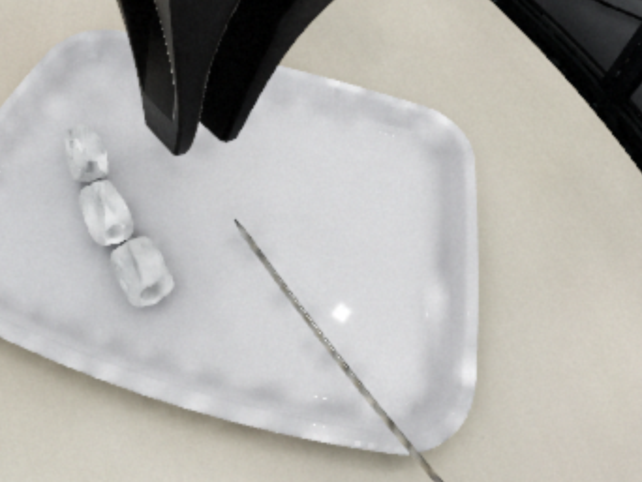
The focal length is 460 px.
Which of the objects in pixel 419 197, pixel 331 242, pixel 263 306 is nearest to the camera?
pixel 263 306

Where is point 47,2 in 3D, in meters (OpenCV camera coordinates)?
(-0.223, -0.187, 0.286)

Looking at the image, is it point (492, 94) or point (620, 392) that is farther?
point (492, 94)

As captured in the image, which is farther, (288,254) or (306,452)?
(288,254)

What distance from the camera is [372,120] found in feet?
0.883

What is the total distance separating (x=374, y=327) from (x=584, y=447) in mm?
133

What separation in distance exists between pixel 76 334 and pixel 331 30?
27.6 cm

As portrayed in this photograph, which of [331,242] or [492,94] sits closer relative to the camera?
[331,242]

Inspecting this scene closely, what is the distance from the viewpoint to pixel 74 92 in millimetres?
240

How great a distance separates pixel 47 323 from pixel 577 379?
26.3 cm

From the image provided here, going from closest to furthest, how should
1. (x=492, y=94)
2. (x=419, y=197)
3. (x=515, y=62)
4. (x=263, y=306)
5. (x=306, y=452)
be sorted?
(x=306, y=452) < (x=263, y=306) < (x=419, y=197) < (x=492, y=94) < (x=515, y=62)

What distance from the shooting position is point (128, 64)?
25.8cm

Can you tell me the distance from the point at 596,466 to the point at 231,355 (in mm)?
195

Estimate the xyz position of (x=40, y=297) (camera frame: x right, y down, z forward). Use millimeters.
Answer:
(-126, 28, 179)

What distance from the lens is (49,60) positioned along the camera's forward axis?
230mm

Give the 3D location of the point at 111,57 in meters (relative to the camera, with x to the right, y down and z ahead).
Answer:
(-0.137, -0.117, 0.256)

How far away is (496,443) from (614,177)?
0.784ft

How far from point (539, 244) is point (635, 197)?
13.0 centimetres

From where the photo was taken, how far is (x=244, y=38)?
0.403 ft

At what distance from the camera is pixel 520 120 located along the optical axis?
1.030ft

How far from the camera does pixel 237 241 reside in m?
0.215

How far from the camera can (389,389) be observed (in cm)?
19.3

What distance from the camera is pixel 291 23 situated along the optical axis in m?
0.117
